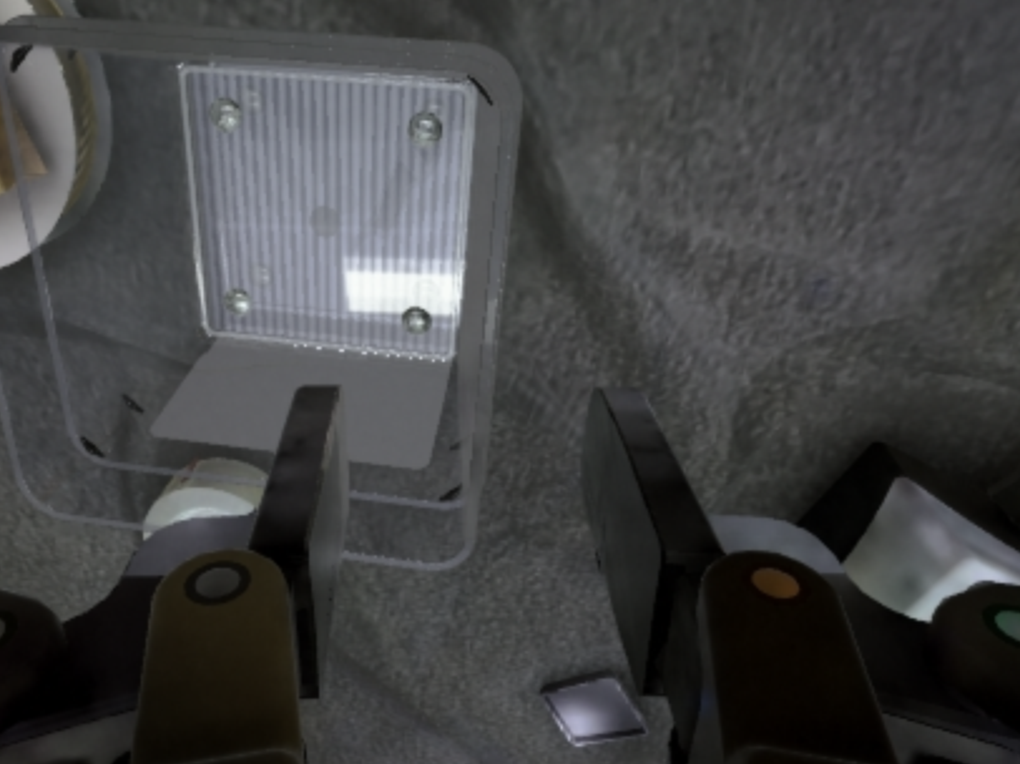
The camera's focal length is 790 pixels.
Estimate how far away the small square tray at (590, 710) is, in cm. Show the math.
Physical span ≈ 3.3 cm
Opposite edges: (555, 719), (632, 700)
Span in pixels = √((632 − 555)² + (719 − 700)²) = 79 px
Distance = focal length × physical span / span in pixels = 790 × 3.3 / 79 = 33.0 cm
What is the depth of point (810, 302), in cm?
22.5
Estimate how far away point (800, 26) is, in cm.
19.4
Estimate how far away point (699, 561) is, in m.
0.078
